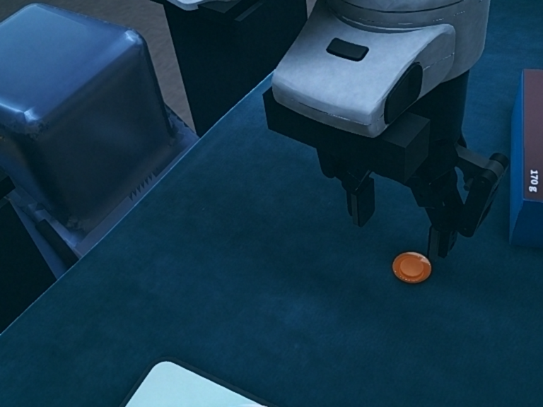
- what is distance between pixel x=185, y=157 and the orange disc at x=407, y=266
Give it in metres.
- 0.252 meters.
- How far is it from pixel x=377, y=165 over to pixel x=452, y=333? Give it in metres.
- 0.194 meters.
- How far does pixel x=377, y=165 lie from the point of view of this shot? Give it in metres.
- 0.330 meters.
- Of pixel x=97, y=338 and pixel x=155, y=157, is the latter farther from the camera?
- Yes.
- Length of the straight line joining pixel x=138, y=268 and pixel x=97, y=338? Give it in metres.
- 0.070 meters.
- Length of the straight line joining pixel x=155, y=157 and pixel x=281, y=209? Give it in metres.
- 0.329 meters.
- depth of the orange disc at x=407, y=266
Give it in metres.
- 0.500 meters.
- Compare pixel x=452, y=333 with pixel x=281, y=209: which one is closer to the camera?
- Pixel x=452, y=333.
